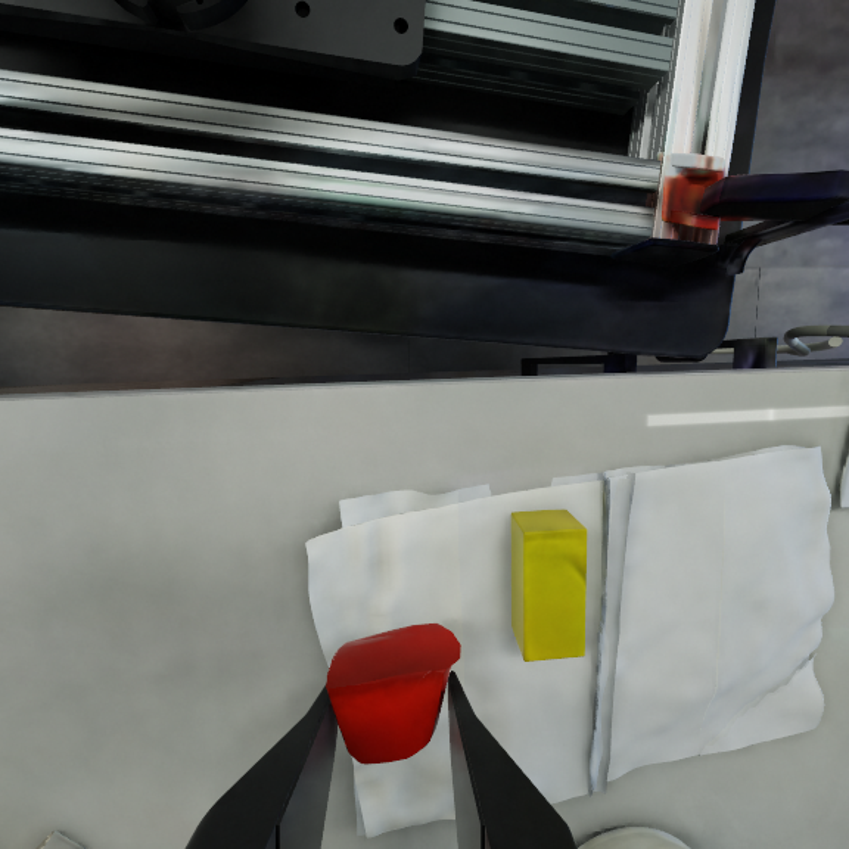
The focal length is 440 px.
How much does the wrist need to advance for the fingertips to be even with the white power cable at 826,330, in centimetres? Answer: approximately 14.2 cm
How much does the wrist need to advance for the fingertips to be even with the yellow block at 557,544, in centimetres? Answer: approximately 1.7 cm
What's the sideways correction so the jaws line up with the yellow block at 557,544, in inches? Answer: 2.8 in to the right
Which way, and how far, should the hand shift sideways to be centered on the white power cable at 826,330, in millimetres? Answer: 307 mm to the right
